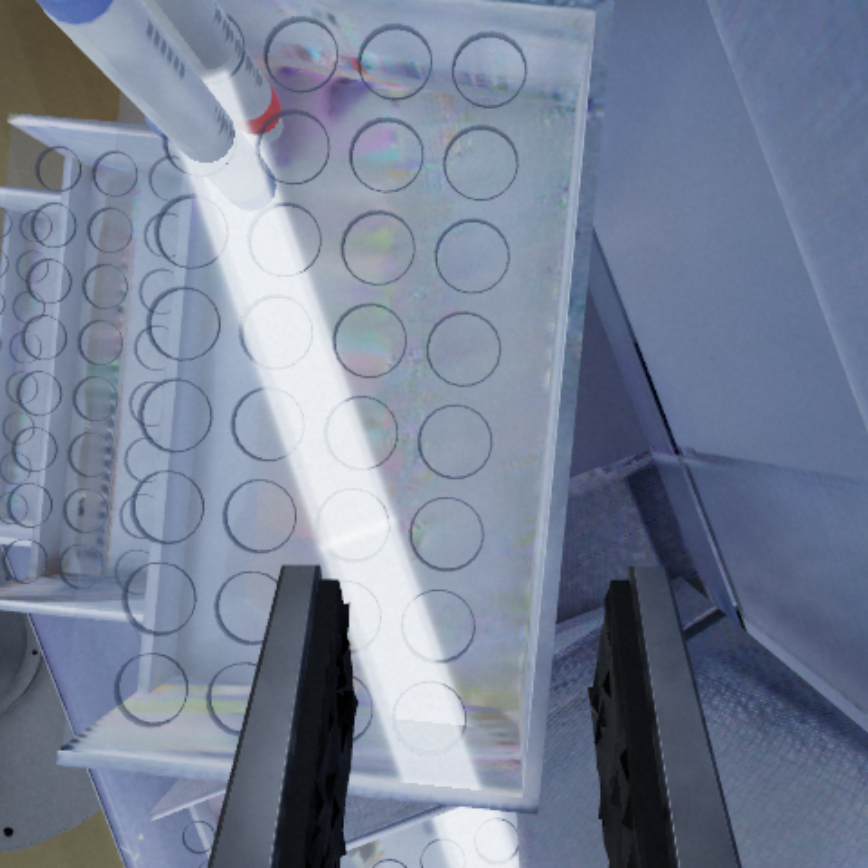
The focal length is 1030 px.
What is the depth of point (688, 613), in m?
0.41
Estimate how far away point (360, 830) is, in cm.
31.0
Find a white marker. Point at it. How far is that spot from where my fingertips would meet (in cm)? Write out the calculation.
Where the fingertips would meet: at (474, 638), depth: about 11.5 cm
White marker: at (199, 136), depth: about 17.5 cm
Ahead = object depth - fingertip depth = 17.5 - 11.5 = 6.0 cm
Right of the fingertips: about -4.6 cm
Down from the fingertips: about -7.3 cm
Straight-line distance = sqrt(ahead^2 + right^2 + down^2) = sqrt(6.0^2 + (-4.6)^2 + (-7.3)^2) = 10.5 cm
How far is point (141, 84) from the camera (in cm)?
14.9
